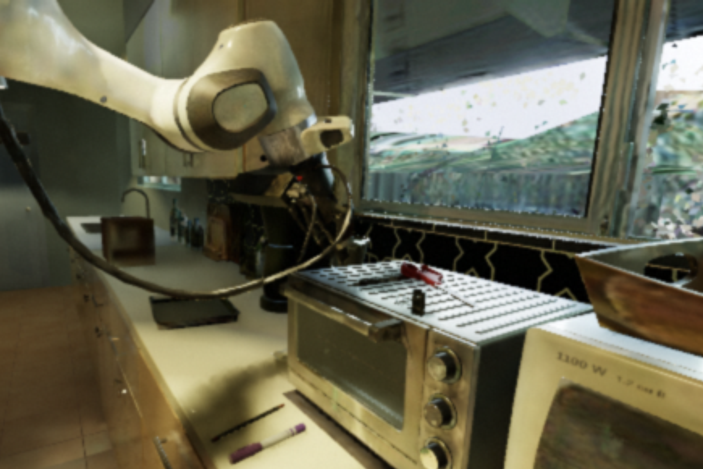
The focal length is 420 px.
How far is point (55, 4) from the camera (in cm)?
40.6
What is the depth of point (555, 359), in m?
0.364
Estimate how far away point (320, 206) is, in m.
0.619
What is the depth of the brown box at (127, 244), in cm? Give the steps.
Physical size ≈ 23.9 cm
Opposite edges: (127, 216), (127, 266)
Apparent size = 266 - 216 = 50 px
Distance from the camera = focal length * physical size / apparent size = 420 * 23.9 / 50 = 200.8 cm
